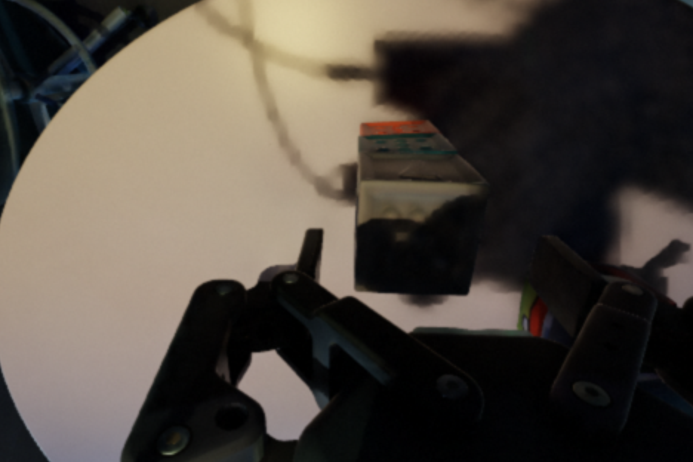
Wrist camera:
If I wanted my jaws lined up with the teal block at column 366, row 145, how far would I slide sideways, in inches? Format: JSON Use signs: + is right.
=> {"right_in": -0.9}
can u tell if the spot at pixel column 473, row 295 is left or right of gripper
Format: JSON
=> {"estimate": "right"}
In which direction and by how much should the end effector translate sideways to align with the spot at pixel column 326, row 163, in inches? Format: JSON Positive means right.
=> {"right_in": -2.0}
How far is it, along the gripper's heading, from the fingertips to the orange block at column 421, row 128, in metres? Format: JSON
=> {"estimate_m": 0.137}
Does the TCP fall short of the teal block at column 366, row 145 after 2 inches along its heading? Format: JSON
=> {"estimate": true}
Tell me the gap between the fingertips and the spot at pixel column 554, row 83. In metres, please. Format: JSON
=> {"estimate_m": 0.208}
